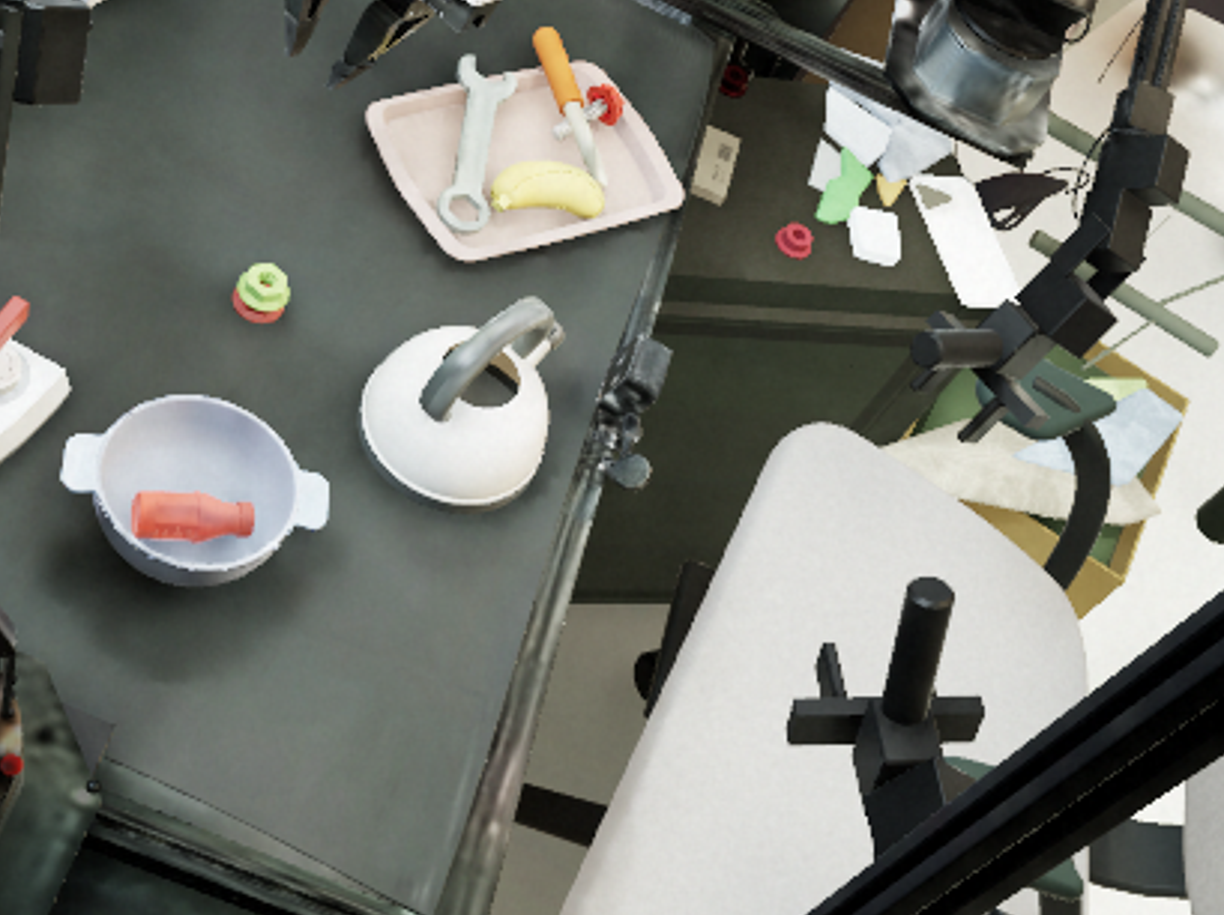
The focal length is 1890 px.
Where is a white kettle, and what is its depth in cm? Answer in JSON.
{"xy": [423, 414], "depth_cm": 117.2}
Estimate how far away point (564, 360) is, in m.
1.311
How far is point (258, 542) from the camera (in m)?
1.127
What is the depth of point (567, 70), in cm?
142.6
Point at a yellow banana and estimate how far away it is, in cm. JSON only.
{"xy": [528, 180], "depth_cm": 134.7}
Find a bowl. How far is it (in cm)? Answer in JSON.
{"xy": [145, 447], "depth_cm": 113.4}
